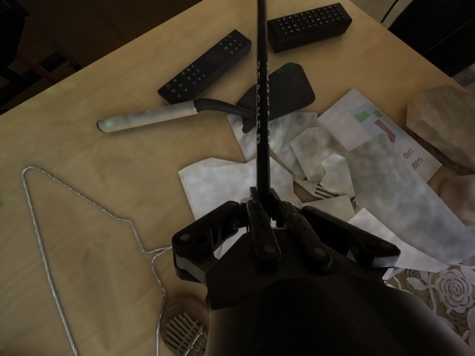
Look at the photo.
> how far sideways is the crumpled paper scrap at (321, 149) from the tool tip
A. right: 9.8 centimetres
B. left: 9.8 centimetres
A
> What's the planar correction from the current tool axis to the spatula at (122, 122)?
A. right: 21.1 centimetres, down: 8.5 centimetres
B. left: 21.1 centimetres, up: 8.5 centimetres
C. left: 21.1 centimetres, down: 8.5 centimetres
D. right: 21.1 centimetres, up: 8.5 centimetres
B
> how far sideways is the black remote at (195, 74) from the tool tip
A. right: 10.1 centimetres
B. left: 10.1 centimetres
B
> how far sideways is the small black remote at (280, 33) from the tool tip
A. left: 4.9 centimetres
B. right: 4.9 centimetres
B
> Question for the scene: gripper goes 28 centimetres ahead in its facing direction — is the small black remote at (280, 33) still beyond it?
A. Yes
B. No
B
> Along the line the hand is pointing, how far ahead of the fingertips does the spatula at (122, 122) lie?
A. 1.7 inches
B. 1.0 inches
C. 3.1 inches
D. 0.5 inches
C
